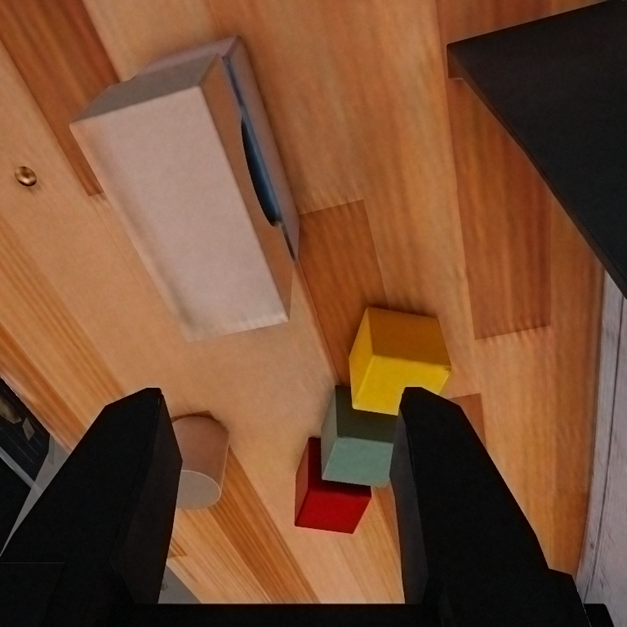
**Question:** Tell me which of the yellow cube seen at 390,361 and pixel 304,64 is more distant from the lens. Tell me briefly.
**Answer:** The yellow cube seen at 390,361 lies farther out.

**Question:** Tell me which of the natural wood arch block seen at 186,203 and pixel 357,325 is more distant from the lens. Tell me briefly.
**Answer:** Pixel 357,325 lies farther out.

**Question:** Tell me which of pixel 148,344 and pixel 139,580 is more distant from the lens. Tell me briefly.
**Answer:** Pixel 148,344 lies farther out.

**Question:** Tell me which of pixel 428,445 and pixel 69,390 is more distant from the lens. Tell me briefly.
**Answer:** Pixel 69,390 lies farther out.

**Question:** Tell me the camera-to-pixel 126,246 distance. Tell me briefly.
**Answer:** Maybe 195 millimeters.

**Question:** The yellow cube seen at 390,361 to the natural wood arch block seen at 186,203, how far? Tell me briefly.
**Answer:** Around 97 millimeters, point to point.

